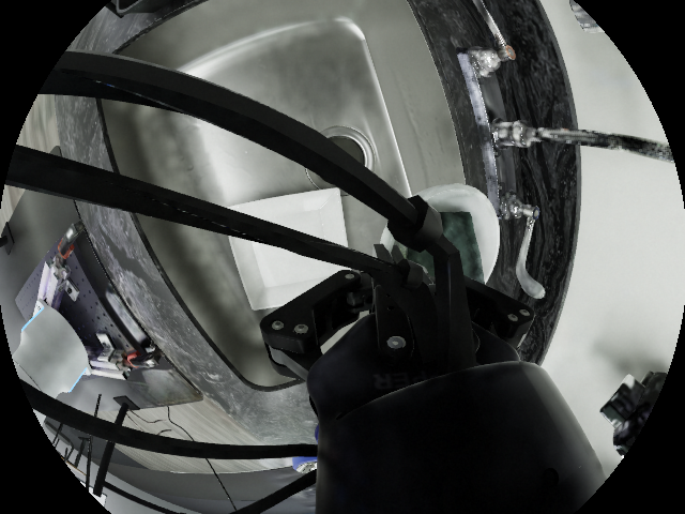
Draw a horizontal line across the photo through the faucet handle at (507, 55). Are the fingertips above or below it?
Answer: below
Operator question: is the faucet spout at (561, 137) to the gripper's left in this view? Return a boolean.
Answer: false
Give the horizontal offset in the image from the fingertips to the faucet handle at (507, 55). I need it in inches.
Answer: 5.9 inches to the right
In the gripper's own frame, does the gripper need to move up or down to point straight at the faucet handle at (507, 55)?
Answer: up
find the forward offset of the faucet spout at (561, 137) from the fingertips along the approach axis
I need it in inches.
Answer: 1.0 inches
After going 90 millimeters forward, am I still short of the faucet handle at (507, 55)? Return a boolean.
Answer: false
